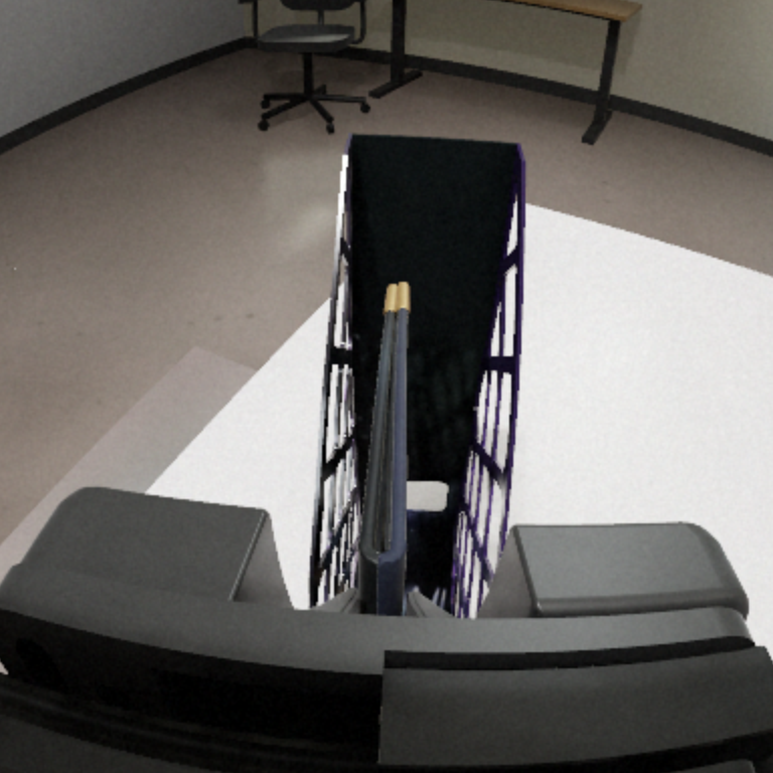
Relative to my gripper, is the point at (x=500, y=176) on the left or the right? Answer: Right
For the black notebook @ (x=389, y=411), give the up-or-down offset from the gripper's boresight in the wrist image. Answer: Up: 2.6cm
I want to know how far the dark magazine file holder @ (x=401, y=208) is from the camera. Answer: 27.3cm
Quick one: gripper-relative move to the point at (x=488, y=149), all three components? Answer: Right: 4.0cm, up: 9.3cm, forward: 15.4cm
